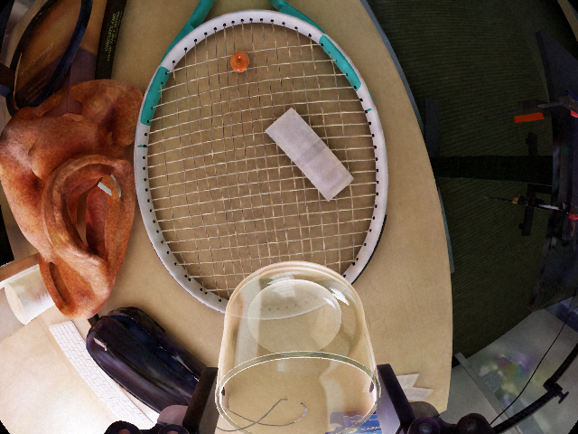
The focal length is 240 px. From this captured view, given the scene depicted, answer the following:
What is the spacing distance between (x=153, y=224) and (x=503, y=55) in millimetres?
1861

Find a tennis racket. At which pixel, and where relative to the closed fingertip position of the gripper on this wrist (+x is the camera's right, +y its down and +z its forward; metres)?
[340, 57], offset (0.047, -0.239, 0.097)

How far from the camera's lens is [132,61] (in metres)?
0.23

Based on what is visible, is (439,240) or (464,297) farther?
(464,297)

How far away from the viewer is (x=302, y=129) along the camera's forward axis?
22.9cm

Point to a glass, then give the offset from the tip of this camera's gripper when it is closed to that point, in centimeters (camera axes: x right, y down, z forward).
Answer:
[324, 344], offset (1.0, -3.0, -2.4)

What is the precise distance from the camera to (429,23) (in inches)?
32.85

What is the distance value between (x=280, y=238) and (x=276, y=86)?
166mm

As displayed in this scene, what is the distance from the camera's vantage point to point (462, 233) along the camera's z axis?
3.417 feet

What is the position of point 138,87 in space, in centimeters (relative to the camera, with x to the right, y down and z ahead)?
(-18.8, -16.2, 23.4)

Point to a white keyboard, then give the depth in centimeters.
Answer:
(73, 347), 28.9 centimeters

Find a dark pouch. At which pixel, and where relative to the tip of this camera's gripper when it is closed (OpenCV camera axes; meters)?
[135,363], offset (-0.221, 0.127, 0.144)

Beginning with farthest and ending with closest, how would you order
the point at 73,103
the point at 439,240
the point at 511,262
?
the point at 511,262, the point at 439,240, the point at 73,103

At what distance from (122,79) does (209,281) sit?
0.29 metres

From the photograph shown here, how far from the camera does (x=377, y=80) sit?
231 mm

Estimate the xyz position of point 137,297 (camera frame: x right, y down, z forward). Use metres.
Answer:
(-0.216, 0.115, 0.288)

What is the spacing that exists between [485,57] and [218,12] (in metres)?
1.51

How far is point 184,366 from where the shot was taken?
0.27 m

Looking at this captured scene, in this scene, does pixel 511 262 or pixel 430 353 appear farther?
pixel 511 262

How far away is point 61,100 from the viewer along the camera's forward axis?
164 mm

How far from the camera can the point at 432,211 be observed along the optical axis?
0.845 ft
